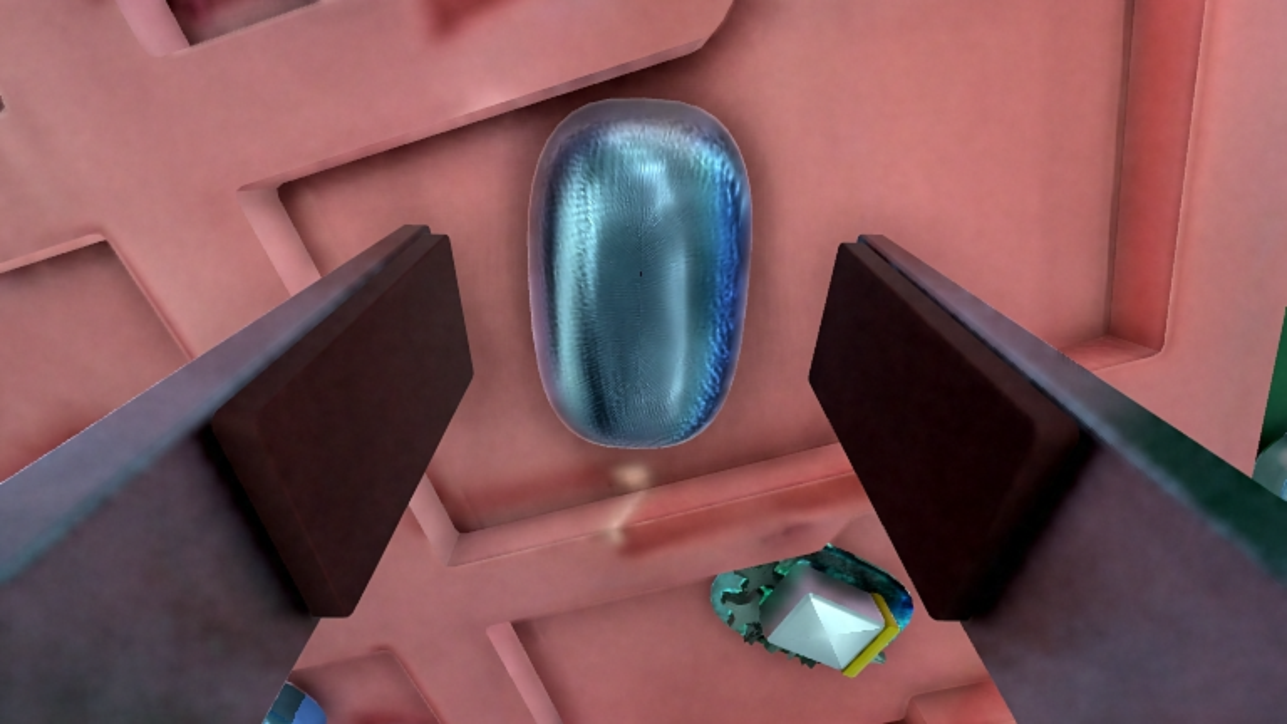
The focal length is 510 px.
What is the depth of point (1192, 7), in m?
0.076
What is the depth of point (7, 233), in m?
0.083
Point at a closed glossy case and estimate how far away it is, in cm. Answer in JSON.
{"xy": [681, 181], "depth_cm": 7.4}
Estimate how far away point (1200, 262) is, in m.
0.089
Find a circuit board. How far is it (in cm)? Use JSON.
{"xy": [820, 587], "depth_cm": 11.8}
